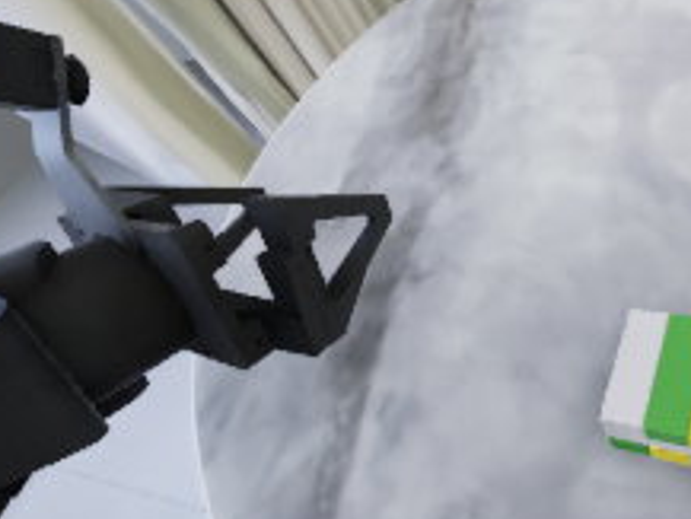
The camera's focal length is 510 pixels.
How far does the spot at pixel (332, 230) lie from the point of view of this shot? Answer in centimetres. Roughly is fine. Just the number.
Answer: 40
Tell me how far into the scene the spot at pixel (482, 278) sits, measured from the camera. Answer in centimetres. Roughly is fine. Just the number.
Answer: 29
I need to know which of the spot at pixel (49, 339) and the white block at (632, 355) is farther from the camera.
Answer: spot at pixel (49, 339)
